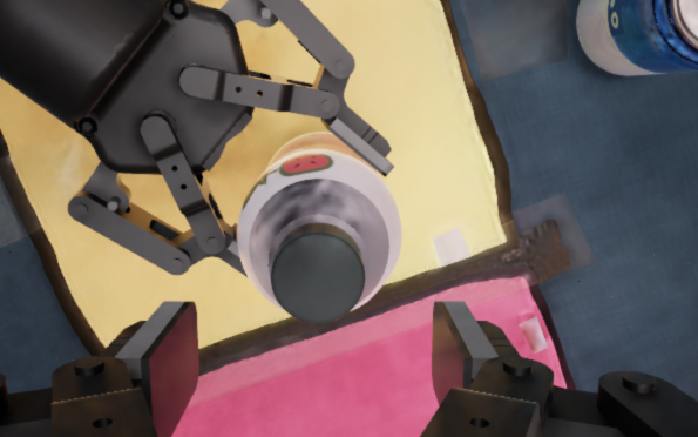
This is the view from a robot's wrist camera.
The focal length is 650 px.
Question: Range to the spot at (177,260), in millimetres? Reply in plain English.
Answer: The depth of the spot at (177,260) is 297 mm.

Question: distance from camera to the spot at (140,353), in millimetres? Reply in plain English.
Answer: The scene depth at the spot at (140,353) is 122 mm.

Question: How far from the camera would you say the spot at (169,411) is, in millimetres? Reply in plain English.
Answer: The spot at (169,411) has a depth from the camera of 133 mm.

Question: Along the viewing direction, how far away is the spot at (668,26), in millimetres? Reply in plain English.
Answer: The spot at (668,26) sits 294 mm from the camera.

Question: In the actual world, the spot at (562,207) is how far from the spot at (75,79), in millimetres? Reply in plain English.
Answer: The distance from the spot at (562,207) to the spot at (75,79) is 295 mm.

Question: Based on this photo, what's the distance between the spot at (177,260) and the spot at (638,417), in millimetres? Reply in plain English.
Answer: The 3D distance between the spot at (177,260) and the spot at (638,417) comes to 234 mm.

